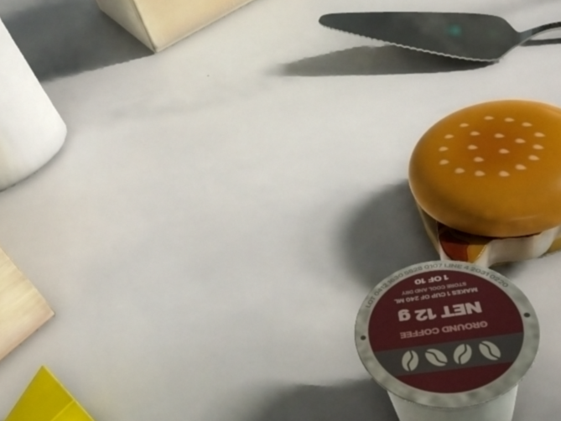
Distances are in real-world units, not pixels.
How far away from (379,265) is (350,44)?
18.7 centimetres

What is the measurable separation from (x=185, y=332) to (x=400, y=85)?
0.185 m

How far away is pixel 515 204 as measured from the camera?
8.57 inches

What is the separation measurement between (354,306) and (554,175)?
3.41 inches

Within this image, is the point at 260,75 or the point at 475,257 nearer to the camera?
the point at 475,257

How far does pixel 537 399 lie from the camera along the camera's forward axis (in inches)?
7.89

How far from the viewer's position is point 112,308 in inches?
10.99

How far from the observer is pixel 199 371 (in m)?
0.241

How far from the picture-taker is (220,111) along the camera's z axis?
0.379 metres

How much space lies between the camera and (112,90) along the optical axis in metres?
0.438

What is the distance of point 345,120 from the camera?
338 millimetres

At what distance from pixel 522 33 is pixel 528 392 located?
22.0 centimetres

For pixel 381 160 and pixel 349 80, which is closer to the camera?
pixel 381 160

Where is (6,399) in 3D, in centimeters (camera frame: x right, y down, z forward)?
(-11.8, 8.1, 25.5)

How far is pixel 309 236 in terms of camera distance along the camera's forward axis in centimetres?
28.0

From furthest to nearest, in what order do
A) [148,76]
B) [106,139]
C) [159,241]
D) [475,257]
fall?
[148,76] → [106,139] → [159,241] → [475,257]

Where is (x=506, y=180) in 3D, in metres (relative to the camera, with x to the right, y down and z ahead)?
(0.079, -0.010, 0.222)
